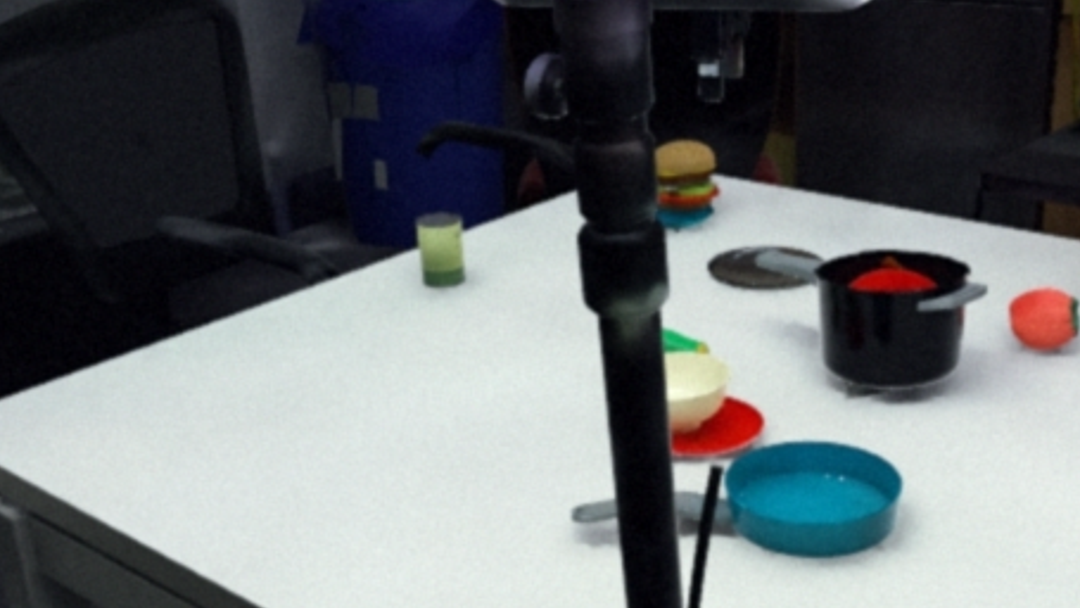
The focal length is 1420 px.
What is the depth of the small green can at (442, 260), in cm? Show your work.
Physical span ≈ 6.9 cm
Edge pixels: (437, 214), (445, 286)
Span in pixels = sqrt((445 - 437)^2 + (286 - 214)^2) = 72 px
Distance from the camera = focal length * physical span / span in pixels = 1420 * 6.9 / 72 = 136.1 cm
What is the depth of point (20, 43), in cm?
213.2
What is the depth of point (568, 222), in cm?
152.5
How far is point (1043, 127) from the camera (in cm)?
312.3
